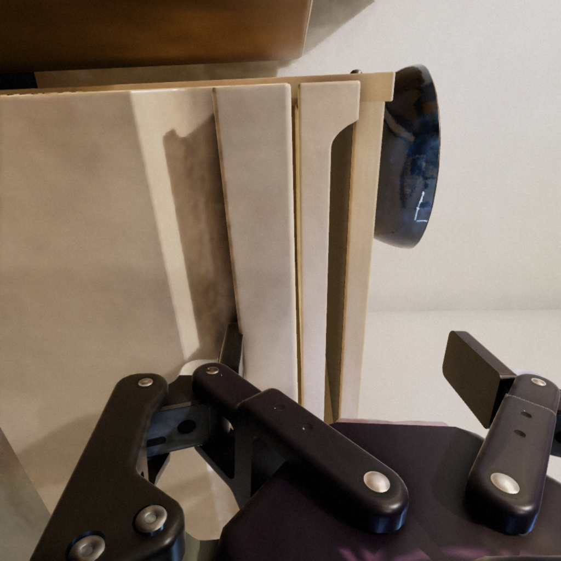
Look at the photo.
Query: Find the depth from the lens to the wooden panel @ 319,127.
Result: 9.3 in
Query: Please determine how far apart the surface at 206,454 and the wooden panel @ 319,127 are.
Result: 7.9 in
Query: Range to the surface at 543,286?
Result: 36.5 in
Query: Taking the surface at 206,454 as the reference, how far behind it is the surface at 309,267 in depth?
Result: 6.9 in
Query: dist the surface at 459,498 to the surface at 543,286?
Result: 41.7 in
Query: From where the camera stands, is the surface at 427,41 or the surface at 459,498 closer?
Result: the surface at 459,498
